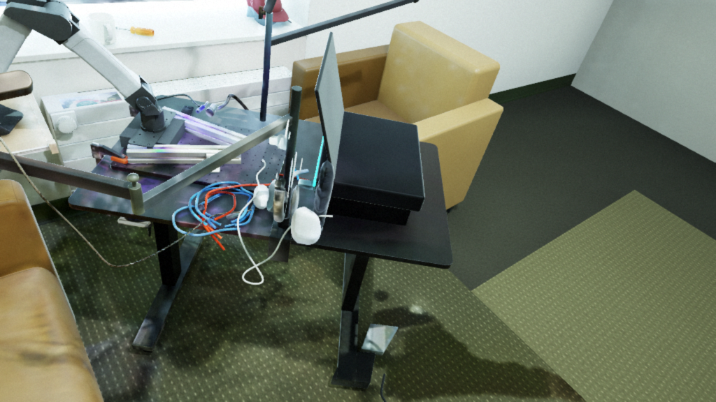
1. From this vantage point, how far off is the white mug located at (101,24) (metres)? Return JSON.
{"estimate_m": 1.7}
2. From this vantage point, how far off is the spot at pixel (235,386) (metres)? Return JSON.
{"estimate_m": 1.6}
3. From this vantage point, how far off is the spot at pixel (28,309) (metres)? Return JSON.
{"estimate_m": 1.2}
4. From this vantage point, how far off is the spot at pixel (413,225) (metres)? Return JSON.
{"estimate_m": 1.3}
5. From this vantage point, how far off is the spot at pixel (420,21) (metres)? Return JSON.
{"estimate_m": 2.3}
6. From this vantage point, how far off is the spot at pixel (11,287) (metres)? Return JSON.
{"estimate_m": 1.2}
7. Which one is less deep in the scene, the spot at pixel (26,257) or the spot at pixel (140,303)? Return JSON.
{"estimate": "spot at pixel (26,257)"}
